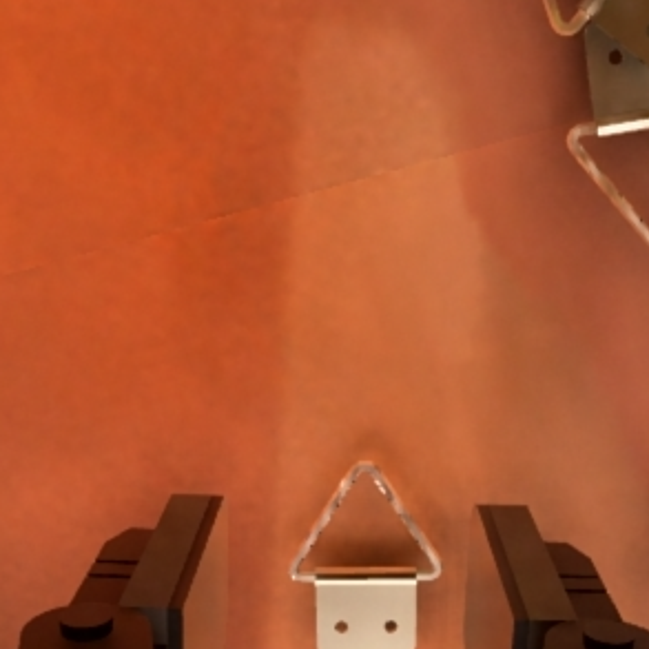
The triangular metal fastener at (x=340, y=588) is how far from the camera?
Depth: 17.2 centimeters.
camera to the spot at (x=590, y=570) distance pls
Roughly 14.2 centimeters.
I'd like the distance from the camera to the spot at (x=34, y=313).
Maybe 16.8 centimeters.
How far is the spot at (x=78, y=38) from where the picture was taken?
Around 16.0 centimeters.
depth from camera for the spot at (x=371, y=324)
The spot at (x=371, y=324) sits about 16.7 centimeters away.
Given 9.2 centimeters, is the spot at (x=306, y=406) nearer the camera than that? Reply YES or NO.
NO
